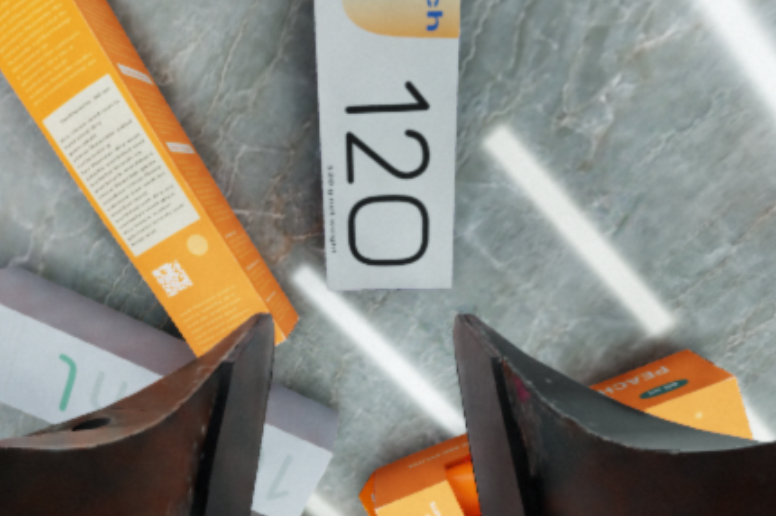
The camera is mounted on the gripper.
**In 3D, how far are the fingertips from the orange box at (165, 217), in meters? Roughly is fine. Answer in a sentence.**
The straight-line distance between the gripper tips and the orange box at (165, 217) is 0.09 m.

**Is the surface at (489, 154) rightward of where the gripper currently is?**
Yes.

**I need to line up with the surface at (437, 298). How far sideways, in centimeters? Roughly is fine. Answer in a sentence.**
The side-to-side move that centers the gripper on the surface at (437, 298) is 4 cm right.

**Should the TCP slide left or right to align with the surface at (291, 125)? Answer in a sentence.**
Relative to the end effector, the surface at (291, 125) falls on the left.

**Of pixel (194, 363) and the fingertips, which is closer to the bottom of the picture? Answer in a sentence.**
Pixel (194, 363) is nearer the bottom of the picture than the fingertips.

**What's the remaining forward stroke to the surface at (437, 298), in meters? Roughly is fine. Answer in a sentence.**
In the gripper's forward direction, the gap from the tips to the surface at (437, 298) measures 0.05 m.

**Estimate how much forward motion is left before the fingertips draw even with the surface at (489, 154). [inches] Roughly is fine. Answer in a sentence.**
The gripper's remaining advance to be level with the surface at (489, 154) is 3 in.

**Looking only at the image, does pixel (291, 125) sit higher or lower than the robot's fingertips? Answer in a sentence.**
Pixel (291, 125) is higher in the image.

